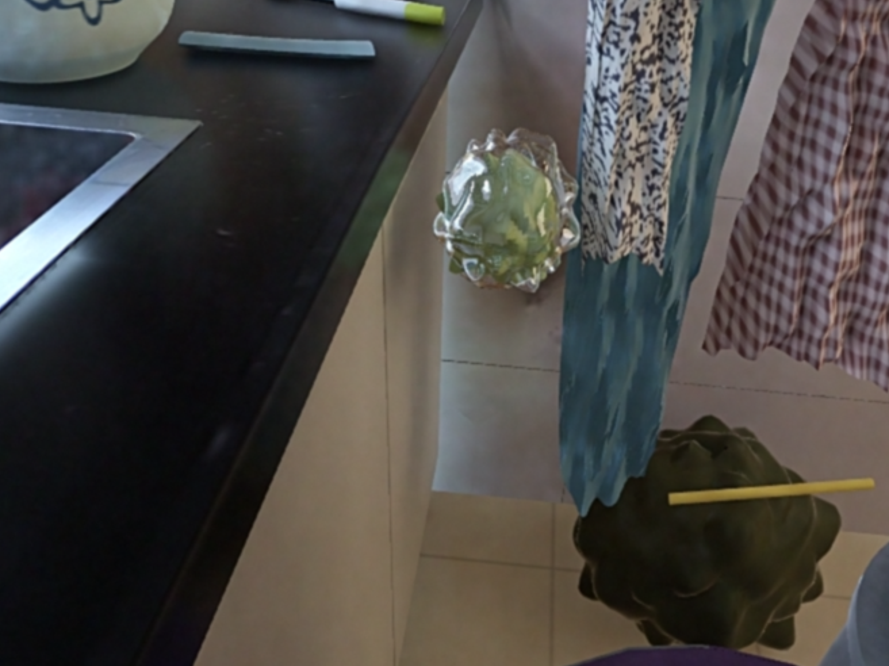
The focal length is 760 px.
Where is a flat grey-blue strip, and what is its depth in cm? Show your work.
Pixel: (244, 43)
Opposite edges: (178, 40), (374, 51)
Span in the image = √((374 − 178)² + (51 − 40)²) = 196 px
Physical span ≈ 13.5 cm
Distance = focal length × physical span ÷ span in the image = 760 × 13.5 ÷ 196 = 52.3 cm
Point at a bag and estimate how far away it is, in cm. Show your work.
Pixel: (504, 180)
Opposite edges: (506, 138), (506, 288)
Span in the image = 288 − 138 = 150 px
Physical span ≈ 11.4 cm
Distance = focal length × physical span ÷ span in the image = 760 × 11.4 ÷ 150 = 57.8 cm
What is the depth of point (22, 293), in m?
0.29
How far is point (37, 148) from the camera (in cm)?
42.2
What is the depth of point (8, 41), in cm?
42.2
